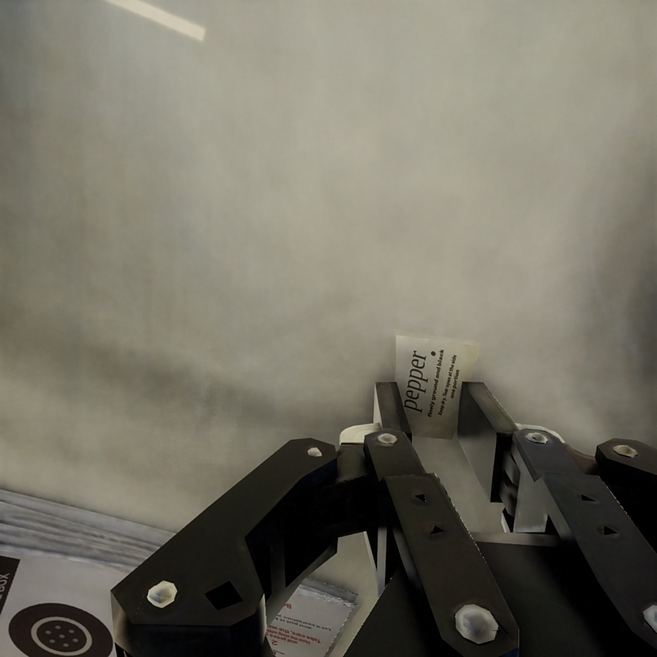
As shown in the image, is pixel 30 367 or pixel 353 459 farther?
pixel 30 367

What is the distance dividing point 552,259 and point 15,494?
0.207 metres

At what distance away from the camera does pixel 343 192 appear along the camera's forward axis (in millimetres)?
138

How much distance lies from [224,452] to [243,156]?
4.10 inches

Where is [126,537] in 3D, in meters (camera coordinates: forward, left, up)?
(0.192, 0.080, -0.082)

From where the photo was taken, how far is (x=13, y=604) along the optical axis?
0.205m

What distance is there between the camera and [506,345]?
15.8 centimetres

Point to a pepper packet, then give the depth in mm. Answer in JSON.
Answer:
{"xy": [439, 385], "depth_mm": 164}

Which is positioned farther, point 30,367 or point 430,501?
point 30,367

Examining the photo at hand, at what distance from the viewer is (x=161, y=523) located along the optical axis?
0.195 meters

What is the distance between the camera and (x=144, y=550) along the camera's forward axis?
0.196 m

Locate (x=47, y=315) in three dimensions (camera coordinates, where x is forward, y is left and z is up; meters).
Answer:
(0.156, 0.089, 0.004)

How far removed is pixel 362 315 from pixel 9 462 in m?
0.144

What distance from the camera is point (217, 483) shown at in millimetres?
186

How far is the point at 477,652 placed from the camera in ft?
0.203

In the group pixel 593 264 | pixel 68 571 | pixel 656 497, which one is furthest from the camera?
pixel 68 571

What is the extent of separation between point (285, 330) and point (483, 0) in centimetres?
10.2

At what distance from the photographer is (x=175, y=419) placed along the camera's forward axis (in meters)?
0.173
